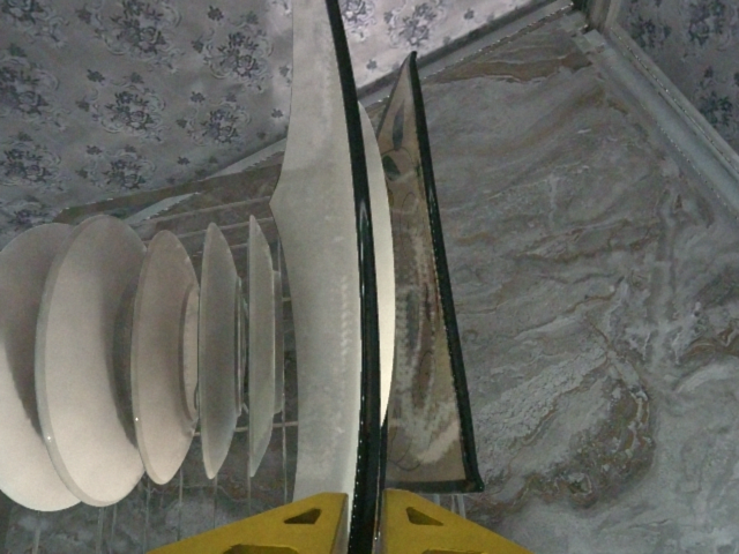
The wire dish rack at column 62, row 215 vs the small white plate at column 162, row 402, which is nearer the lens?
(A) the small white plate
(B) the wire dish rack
A
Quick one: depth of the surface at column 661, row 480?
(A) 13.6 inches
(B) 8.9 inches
A
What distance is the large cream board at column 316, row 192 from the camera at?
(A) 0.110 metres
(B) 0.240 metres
B
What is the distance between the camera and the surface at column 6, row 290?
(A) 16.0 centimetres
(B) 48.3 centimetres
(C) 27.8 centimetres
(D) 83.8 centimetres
C
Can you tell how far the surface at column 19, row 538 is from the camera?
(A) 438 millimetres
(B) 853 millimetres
A
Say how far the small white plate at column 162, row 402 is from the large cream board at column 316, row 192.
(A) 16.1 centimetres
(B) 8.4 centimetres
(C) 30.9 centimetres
A
